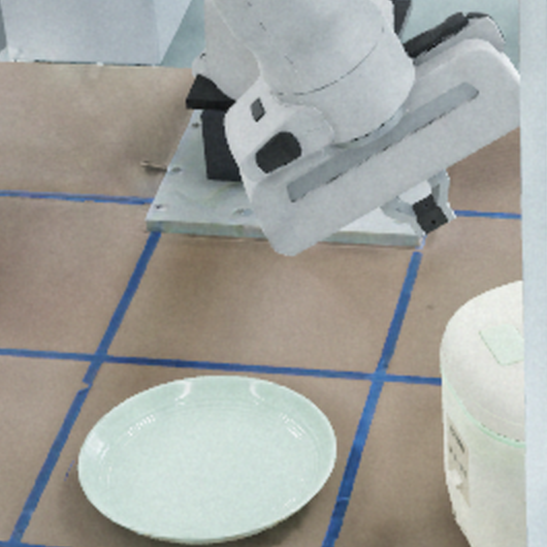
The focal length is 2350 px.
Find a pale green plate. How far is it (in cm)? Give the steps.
Position in the image: (141, 475)
Edges: (78, 460), (334, 460)
Size in the image = 334 − 78 = 256 px
Physical size ≈ 19.7 cm
Depth = focal length × physical size ÷ size in the image = 2350 × 19.7 ÷ 256 = 180.8 cm
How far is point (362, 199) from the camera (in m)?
1.571
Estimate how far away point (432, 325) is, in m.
1.962
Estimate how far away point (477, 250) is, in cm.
204.5
